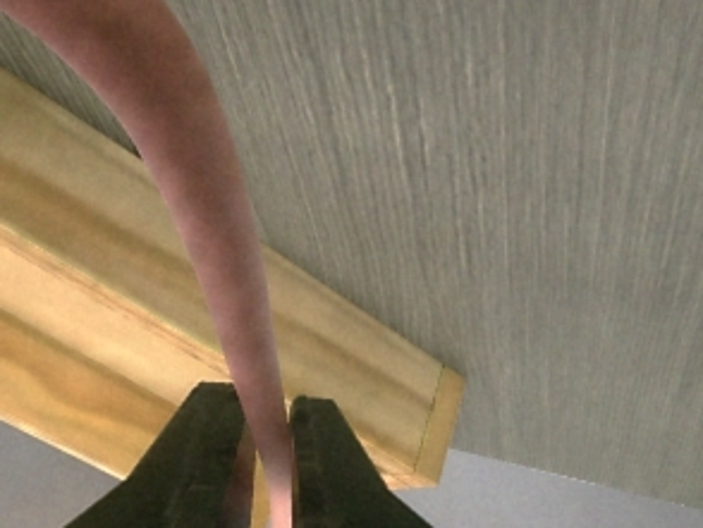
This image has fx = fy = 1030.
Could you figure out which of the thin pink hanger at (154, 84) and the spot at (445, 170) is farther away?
the spot at (445, 170)

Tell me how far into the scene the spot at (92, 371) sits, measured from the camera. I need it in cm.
60.1cm

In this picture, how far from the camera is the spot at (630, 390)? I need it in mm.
437mm

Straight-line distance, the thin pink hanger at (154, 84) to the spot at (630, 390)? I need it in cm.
42.3cm

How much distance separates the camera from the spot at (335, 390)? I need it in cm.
42.6cm

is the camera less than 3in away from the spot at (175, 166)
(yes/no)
yes

